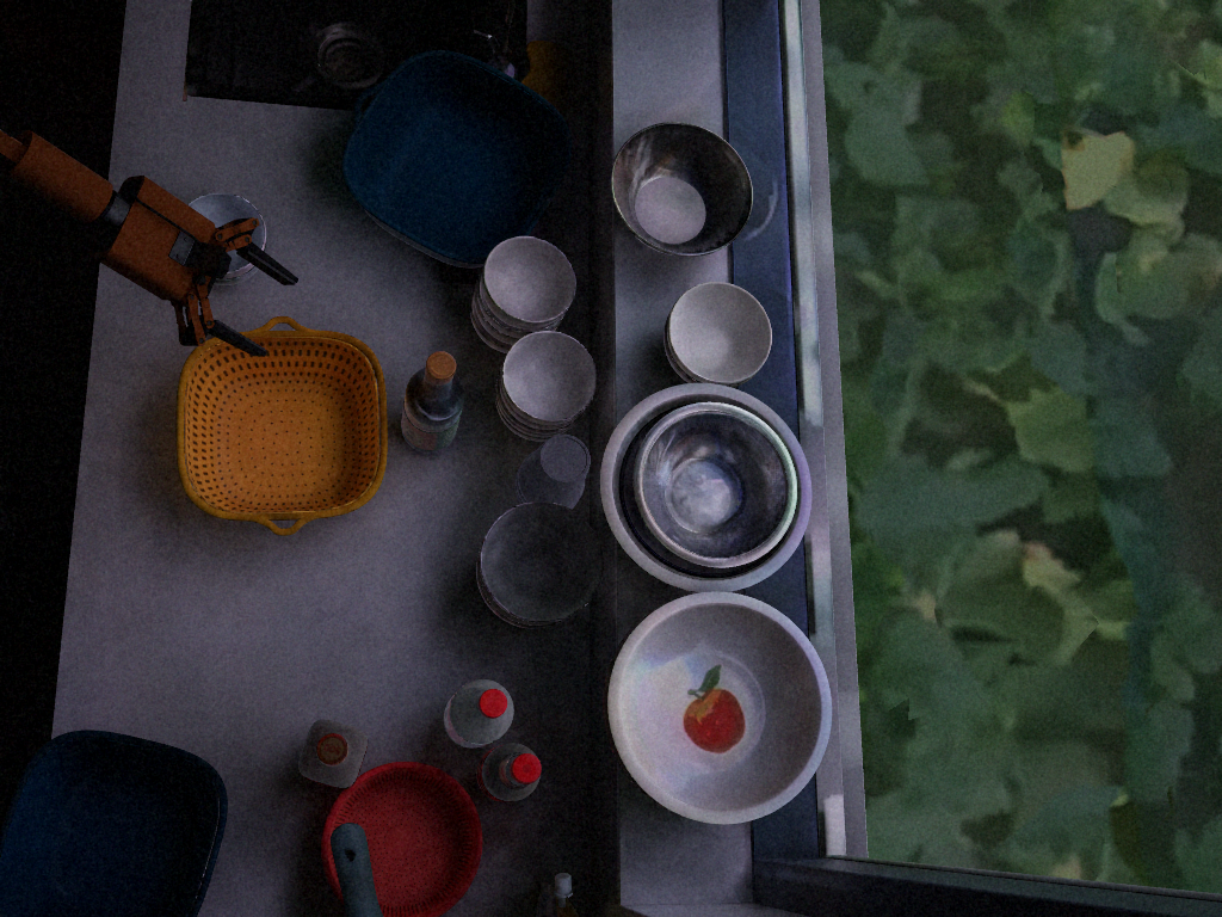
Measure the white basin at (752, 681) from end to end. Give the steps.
Real size ~ 22.7 cm
Endpoints: (637, 625), (801, 789)
Size in pixels = sqrt((801 - 637)**2 + (789 - 625)**2) = 232 px
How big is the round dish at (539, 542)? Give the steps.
Real size ~ 14.1 cm
Endpoints: (479, 562), (603, 562)
Size in pixels = 603 - 479 = 124 px
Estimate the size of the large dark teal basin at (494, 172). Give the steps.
Real size ~ 26.5 cm
Endpoints: (355, 101), (545, 209)
Size in pixels = sqrt((545 - 355)**2 + (209 - 101)**2) = 219 px
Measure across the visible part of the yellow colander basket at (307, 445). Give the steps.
Real size ~ 26.0 cm
Endpoints: (281, 316), (281, 536)
Size in pixels = 536 - 316 = 220 px
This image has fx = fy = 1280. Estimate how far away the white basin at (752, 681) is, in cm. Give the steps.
Depth = focal length * real size / size in pixels = 1280 * 22.7 / 232 = 125.2 cm
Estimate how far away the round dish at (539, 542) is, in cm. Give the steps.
Depth = focal length * real size / size in pixels = 1280 * 14.1 / 124 = 145.5 cm
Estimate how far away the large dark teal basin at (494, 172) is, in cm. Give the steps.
Depth = focal length * real size / size in pixels = 1280 * 26.5 / 219 = 154.9 cm
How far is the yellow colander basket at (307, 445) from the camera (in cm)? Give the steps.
Depth = focal length * real size / size in pixels = 1280 * 26.0 / 220 = 151.3 cm
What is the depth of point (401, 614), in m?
1.509
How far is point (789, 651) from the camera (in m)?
1.313
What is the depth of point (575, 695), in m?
1.524
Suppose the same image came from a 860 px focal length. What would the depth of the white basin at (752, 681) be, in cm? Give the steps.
Depth = focal length * real size / size in pixels = 860 * 22.7 / 232 = 84.1 cm
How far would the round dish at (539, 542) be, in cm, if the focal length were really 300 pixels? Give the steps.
Depth = focal length * real size / size in pixels = 300 * 14.1 / 124 = 34.1 cm
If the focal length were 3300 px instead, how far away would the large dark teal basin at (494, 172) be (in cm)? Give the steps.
Depth = focal length * real size / size in pixels = 3300 * 26.5 / 219 = 399.3 cm
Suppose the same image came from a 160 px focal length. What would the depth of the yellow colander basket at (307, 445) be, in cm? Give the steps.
Depth = focal length * real size / size in pixels = 160 * 26.0 / 220 = 18.9 cm
